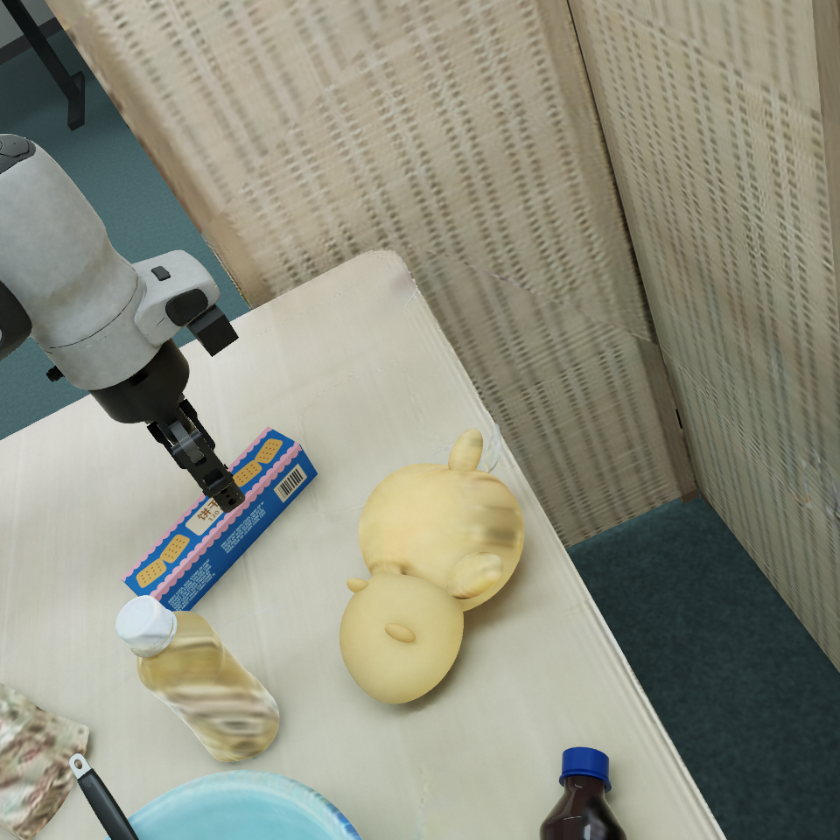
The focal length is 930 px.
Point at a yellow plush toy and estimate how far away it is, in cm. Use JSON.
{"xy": [414, 640], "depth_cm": 67.2}
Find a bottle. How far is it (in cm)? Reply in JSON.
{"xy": [253, 717], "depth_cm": 73.0}
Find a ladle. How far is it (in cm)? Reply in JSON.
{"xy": [104, 809], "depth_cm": 65.3}
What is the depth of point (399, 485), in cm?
73.4
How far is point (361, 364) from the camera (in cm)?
103.5
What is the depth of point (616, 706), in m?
0.66
